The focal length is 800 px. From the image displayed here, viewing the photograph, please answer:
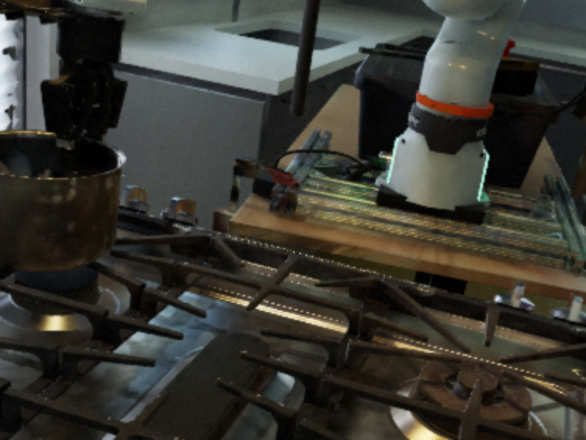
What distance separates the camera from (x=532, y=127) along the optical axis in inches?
55.00

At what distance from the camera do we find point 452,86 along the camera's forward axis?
1.20 m

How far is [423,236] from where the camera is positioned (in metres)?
1.26

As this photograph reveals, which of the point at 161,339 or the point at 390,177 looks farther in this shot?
the point at 390,177

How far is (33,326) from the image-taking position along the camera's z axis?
33.97 inches

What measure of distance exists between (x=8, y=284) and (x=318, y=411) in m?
0.33

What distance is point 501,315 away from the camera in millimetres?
890

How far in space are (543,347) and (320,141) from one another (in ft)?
2.54

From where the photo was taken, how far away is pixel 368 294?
0.93 m

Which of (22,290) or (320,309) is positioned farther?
(320,309)

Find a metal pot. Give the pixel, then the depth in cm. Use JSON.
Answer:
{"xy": [44, 223], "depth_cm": 79.4}

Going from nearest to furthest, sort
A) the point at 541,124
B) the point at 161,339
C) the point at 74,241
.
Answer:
1. the point at 74,241
2. the point at 161,339
3. the point at 541,124

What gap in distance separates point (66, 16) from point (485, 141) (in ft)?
2.69

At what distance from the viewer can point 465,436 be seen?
0.64m

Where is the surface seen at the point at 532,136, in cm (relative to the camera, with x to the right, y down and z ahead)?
(42.0, -14.5, 140.4)

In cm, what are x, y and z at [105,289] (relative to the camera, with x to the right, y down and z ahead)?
(-22.7, 8.5, 97.5)

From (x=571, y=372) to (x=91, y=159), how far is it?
596mm

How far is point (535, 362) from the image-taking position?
89.9 cm
